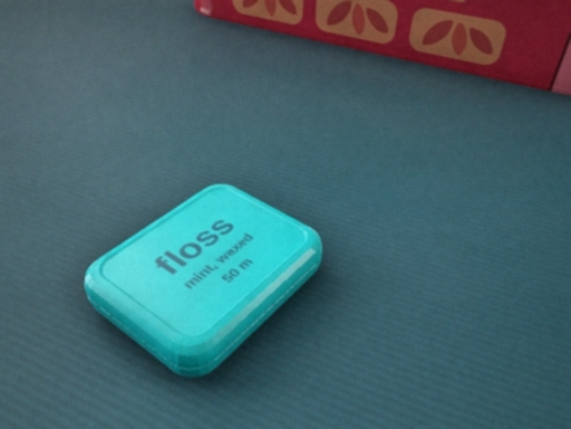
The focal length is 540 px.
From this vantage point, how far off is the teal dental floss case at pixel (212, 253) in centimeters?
13.7
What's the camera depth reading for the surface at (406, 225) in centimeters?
16.6
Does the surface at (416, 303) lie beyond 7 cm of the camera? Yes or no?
yes
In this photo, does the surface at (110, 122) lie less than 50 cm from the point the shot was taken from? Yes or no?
yes
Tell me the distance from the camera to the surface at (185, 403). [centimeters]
12.0
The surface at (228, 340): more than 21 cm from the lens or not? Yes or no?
no
